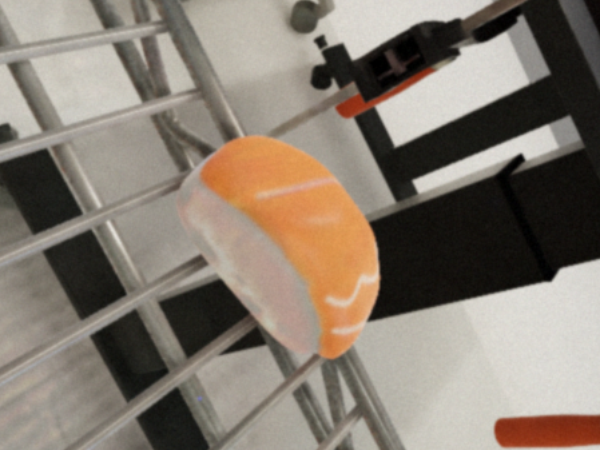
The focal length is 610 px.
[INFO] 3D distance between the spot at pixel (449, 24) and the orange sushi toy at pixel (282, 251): 20.0 centimeters
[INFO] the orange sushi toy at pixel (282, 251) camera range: 13.7 centimeters
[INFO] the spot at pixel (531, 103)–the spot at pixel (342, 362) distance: 110.8 centimeters
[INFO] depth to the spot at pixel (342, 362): 17.3 centimeters
